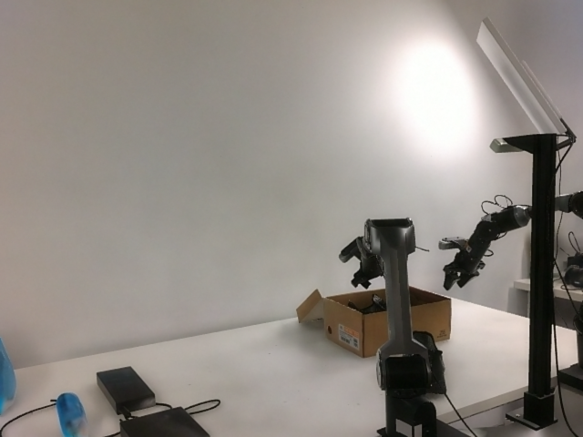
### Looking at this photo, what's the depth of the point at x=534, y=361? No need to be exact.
roughly 111 cm

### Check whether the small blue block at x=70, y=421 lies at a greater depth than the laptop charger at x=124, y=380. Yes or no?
no

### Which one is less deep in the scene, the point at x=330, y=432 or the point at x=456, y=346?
the point at x=330, y=432

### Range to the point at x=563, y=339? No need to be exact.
roughly 159 cm

